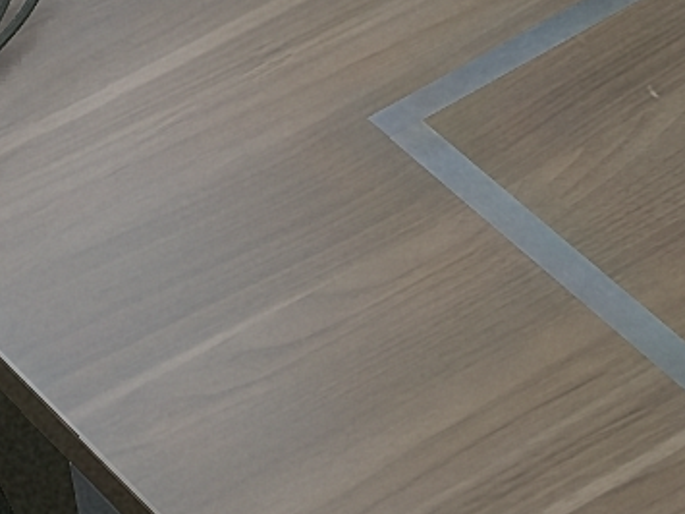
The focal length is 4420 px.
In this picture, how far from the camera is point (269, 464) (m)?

1.82 meters

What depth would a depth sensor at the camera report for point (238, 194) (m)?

1.95 meters

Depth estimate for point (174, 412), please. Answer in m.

1.85 meters

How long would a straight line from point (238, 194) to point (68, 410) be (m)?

0.15 meters

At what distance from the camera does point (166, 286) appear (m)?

1.91 meters

